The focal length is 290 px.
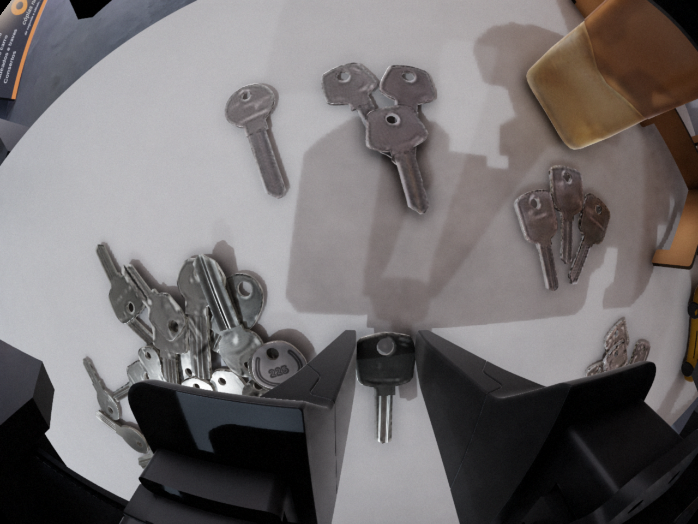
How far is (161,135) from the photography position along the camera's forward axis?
11.5 cm

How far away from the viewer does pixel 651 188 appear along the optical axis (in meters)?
0.108

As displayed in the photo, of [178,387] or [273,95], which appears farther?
[273,95]

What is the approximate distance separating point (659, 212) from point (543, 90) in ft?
0.380

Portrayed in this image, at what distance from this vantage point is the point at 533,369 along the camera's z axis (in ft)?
0.384

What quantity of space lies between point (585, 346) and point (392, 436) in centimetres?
11.1

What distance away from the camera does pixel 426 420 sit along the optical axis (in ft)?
0.394

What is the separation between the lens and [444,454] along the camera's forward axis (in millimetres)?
69

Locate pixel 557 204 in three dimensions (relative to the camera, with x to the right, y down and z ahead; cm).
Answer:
(9.5, -2.6, 10.9)

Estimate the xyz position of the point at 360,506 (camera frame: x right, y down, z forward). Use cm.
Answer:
(0.6, 13.7, 12.5)

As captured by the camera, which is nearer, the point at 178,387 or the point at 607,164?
the point at 178,387

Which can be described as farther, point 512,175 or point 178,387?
point 512,175

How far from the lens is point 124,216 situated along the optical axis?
0.386 feet

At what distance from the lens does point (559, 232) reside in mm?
113

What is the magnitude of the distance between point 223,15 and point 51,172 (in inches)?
5.92

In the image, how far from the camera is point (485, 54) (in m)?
0.108

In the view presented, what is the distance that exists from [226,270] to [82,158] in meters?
0.125
